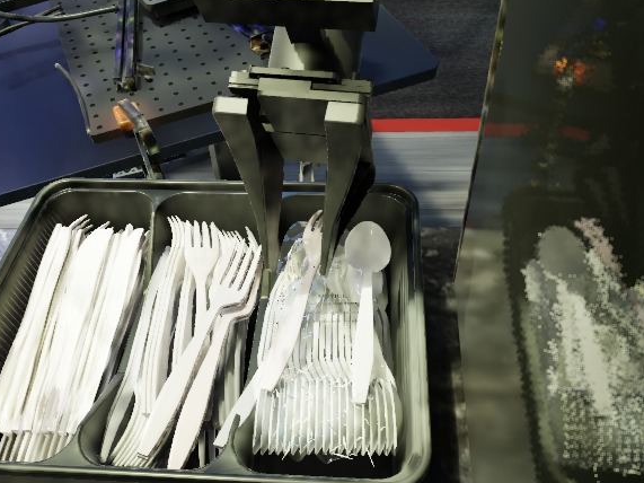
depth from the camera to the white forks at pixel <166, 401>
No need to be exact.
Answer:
Looks like 39 centimetres.
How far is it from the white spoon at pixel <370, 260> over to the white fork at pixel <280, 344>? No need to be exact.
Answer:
About 10 centimetres.
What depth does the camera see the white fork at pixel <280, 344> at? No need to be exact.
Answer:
It's roughly 41 centimetres from the lens.
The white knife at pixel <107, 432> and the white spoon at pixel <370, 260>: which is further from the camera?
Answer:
The white spoon sits farther back.
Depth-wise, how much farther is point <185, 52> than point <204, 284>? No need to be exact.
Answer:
About 40 centimetres further away.
